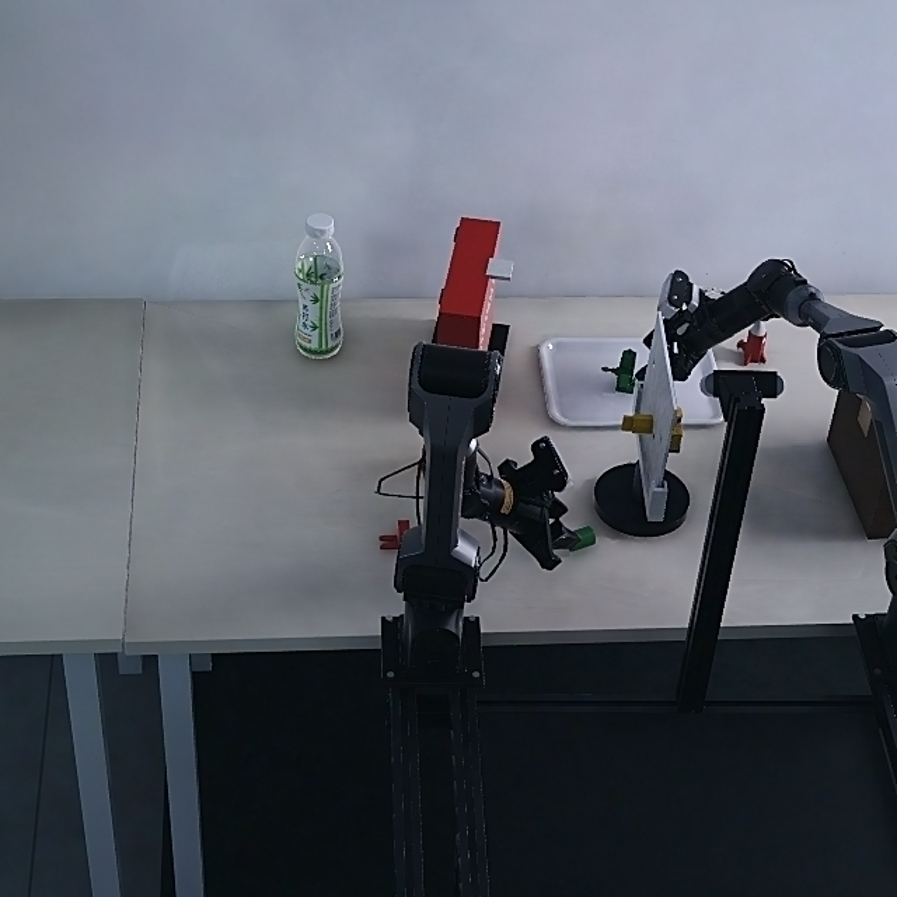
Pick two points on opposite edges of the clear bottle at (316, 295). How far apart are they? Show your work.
Physical size ~ 6.0 cm
Edge pixels: (298, 295), (340, 295)
Size in pixels = 340 - 298 = 42 px
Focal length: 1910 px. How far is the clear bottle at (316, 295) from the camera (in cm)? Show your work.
Depth = focal length * physical size / size in pixels = 1910 * 6.0 / 42 = 272.9 cm
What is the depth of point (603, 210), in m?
2.845
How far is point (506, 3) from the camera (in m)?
2.603
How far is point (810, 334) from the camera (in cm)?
290.5
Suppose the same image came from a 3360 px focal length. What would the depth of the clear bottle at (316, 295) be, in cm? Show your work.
Depth = focal length * physical size / size in pixels = 3360 * 6.0 / 42 = 480.0 cm
